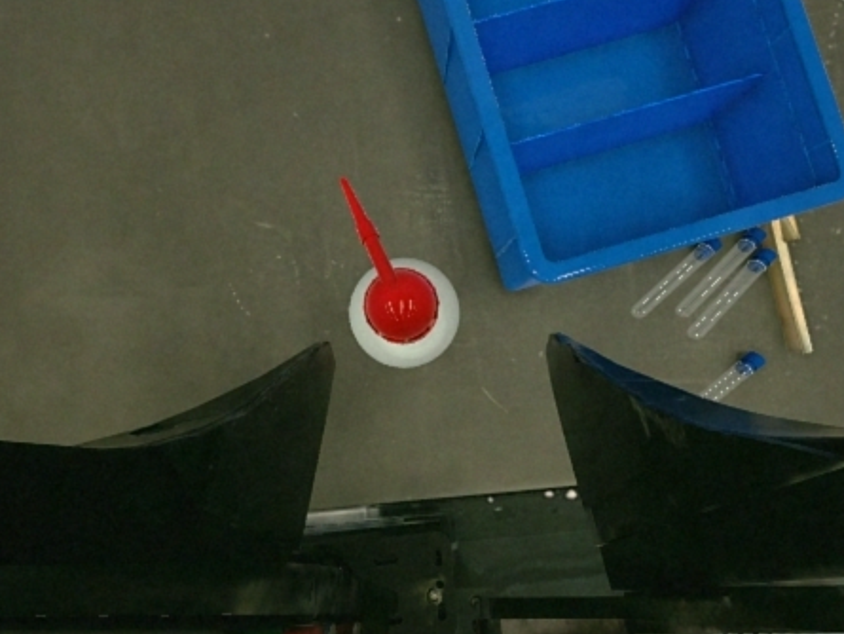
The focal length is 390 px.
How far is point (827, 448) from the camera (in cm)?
4.4
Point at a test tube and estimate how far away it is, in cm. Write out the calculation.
Pixel: (736, 259)
Edge pixels: (679, 315), (750, 241)
Size in pixels = √((750 - 679)² + (315 - 241)²) = 103 px
Real size ≈ 7.8 cm
Distance = focal length × real size / size in pixels = 390 × 7.8 / 103 = 29.5 cm
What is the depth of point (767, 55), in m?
0.244
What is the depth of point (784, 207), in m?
0.221
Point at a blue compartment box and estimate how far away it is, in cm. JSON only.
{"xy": [659, 112], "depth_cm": 25.9}
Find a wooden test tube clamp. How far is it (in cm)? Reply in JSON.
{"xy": [782, 268], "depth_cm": 29.5}
